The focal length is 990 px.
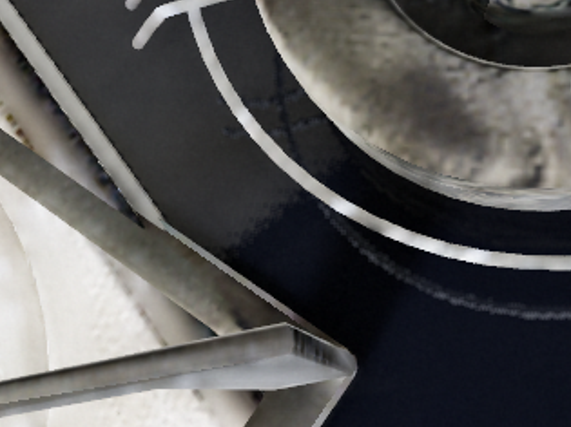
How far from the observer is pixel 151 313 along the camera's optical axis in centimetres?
23.1

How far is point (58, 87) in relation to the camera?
0.826ft

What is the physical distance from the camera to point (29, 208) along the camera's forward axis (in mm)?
244

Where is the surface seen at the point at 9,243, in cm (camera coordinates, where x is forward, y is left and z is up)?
(24.2, 6.7, -0.7)

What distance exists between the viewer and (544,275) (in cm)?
21.5

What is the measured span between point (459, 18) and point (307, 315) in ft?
0.248

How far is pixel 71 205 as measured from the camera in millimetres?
242

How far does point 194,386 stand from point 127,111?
0.089 meters

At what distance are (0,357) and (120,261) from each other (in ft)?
0.120

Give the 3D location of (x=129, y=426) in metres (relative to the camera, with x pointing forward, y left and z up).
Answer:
(0.226, 0.036, -0.049)

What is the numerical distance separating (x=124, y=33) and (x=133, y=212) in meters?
0.049

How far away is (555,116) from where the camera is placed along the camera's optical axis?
190 mm

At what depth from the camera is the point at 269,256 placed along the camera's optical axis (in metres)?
0.232

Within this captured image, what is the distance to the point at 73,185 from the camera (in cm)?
24.3

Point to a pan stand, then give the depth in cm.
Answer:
(289, 366), 17.9 cm
